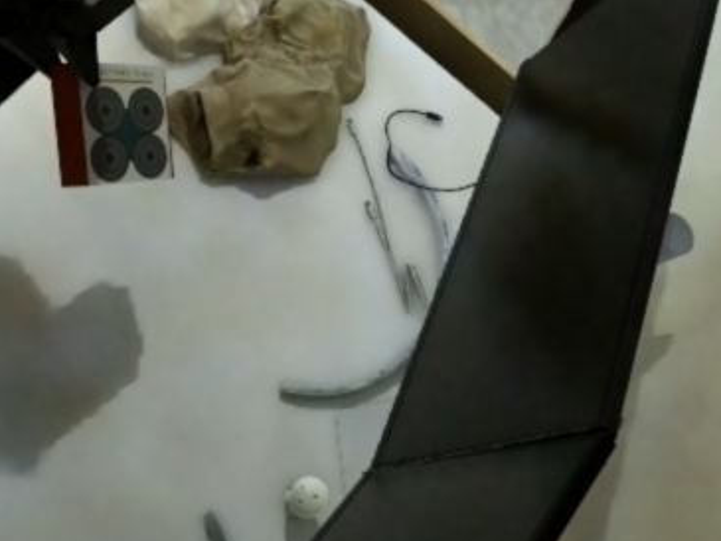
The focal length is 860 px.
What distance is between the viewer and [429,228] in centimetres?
129.2

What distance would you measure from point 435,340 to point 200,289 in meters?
0.331

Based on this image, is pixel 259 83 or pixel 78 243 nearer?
pixel 78 243

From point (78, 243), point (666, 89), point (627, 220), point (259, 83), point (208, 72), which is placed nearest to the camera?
point (627, 220)

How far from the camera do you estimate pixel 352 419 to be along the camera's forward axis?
1141 millimetres

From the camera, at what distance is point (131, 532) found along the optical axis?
98.6cm

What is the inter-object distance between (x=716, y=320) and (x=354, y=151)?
0.579 meters

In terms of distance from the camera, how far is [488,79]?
147.2cm

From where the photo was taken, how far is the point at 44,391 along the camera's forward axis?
99.0 centimetres

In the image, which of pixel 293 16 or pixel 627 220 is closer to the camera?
pixel 627 220

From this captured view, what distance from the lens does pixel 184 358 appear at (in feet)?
3.519

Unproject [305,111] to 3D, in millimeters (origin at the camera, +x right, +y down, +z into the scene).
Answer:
(-75, -217, 1168)

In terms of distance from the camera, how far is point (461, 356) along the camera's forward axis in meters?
0.879

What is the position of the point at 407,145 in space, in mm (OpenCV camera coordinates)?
(73, -193, 1321)

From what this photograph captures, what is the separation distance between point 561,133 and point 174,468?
594 mm

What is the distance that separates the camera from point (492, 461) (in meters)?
0.717

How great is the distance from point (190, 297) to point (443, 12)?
663mm

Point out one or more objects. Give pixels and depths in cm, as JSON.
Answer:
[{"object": "monitor", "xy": [585, 137], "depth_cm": 89.5}, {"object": "crumpled brown cloth", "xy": [319, 40], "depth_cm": 127.5}]
